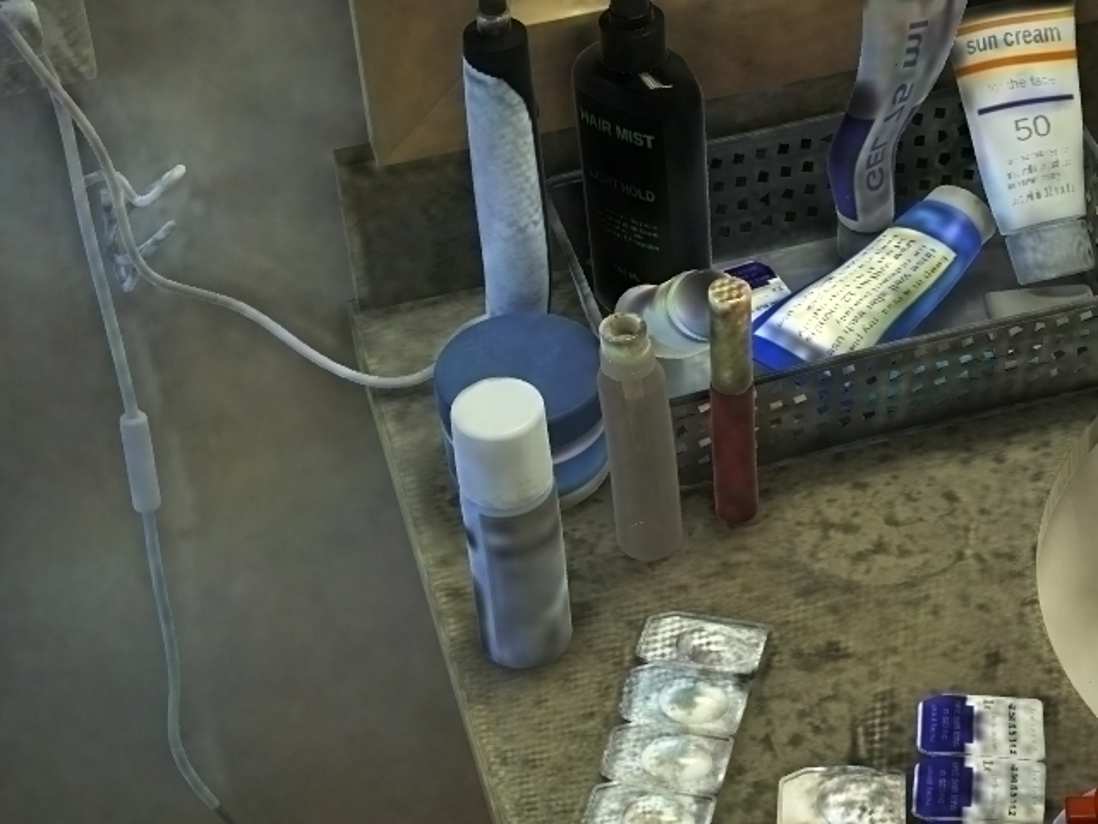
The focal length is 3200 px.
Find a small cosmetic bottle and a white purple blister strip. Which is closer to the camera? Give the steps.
Small cosmetic bottle: at (649, 533), depth ≈ 125.3 cm
White purple blister strip: at (989, 787), depth ≈ 113.5 cm
Comparison: 113.5 < 125.3
Closer: white purple blister strip
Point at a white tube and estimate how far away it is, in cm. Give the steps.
Location: (1042, 150)
Edge pixels: (972, 144), (1082, 135)
Apparent span = √((1082 − 972)² + (144 − 135)²) = 110 px
Actual span ≈ 4.6 cm
Distance from the camera = focal length × actual span / apparent span = 3200 × 4.6 / 110 = 133.8 cm
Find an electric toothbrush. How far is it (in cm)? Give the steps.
Location: (505, 256)
Edge pixels: (472, 171), (543, 164)
Apparent span = √((543 − 472)² + (171 − 164)²) = 71 px
Actual span ≈ 2.9 cm
Distance from the camera = focal length × actual span / apparent span = 3200 × 2.9 / 71 = 130.7 cm
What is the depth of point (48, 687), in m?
1.514
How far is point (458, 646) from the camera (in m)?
1.239
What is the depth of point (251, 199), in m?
1.360
